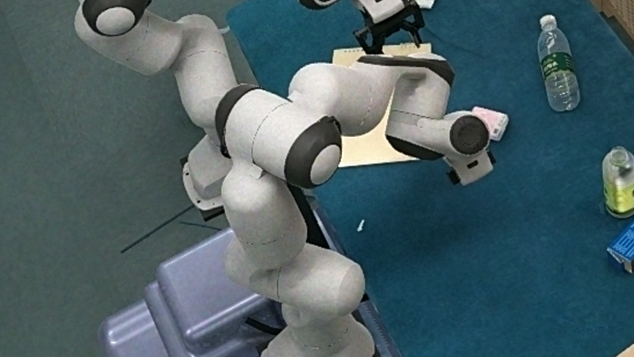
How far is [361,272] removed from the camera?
223.7cm

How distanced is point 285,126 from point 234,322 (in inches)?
30.00

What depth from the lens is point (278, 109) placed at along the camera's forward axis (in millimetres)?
2011

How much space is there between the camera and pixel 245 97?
6.697ft

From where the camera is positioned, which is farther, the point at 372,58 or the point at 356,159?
the point at 356,159

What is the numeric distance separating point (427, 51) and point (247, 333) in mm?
725

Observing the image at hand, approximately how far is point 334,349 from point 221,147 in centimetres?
53.6

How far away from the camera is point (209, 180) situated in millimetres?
2759

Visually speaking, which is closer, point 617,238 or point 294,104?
point 294,104

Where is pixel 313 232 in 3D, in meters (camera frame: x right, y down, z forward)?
(-0.008, 0.122, 3.008)

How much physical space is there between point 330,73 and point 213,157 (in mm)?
739

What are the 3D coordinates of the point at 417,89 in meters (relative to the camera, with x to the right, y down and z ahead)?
(0.175, -0.154, 2.319)

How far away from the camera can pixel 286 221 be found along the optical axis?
2084 mm

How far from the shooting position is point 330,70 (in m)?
2.06

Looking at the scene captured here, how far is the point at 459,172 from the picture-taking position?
243.8 cm

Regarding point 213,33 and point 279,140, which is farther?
point 213,33

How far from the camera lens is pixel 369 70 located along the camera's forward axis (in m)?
2.17

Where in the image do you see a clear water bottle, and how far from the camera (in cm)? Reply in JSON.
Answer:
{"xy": [560, 80], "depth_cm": 269.2}
